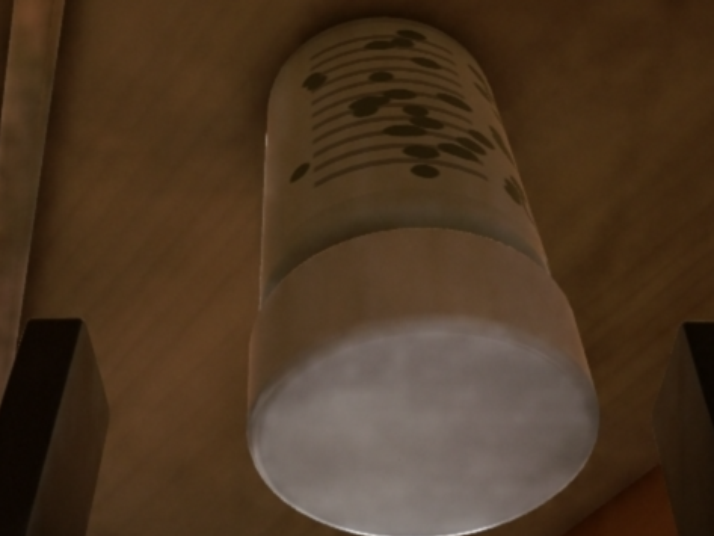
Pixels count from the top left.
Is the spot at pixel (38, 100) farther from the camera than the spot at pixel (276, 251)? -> Yes
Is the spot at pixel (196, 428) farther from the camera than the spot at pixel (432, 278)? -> Yes
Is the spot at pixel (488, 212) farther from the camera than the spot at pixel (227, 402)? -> No
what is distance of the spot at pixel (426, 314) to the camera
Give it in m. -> About 0.107 meters
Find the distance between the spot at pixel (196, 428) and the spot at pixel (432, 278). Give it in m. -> About 0.130 meters
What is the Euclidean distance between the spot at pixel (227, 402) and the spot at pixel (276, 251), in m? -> About 0.098 meters
